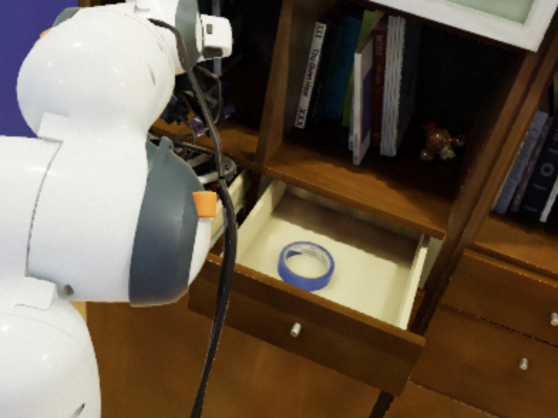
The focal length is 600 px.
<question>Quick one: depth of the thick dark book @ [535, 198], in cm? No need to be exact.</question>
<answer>approximately 104 cm</answer>
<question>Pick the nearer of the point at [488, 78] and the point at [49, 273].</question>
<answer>the point at [49, 273]</answer>
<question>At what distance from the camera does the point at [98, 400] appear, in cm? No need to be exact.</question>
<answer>approximately 44 cm</answer>
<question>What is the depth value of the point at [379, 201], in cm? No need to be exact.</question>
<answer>approximately 104 cm</answer>
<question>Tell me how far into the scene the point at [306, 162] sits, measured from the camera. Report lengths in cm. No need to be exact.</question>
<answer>approximately 109 cm</answer>
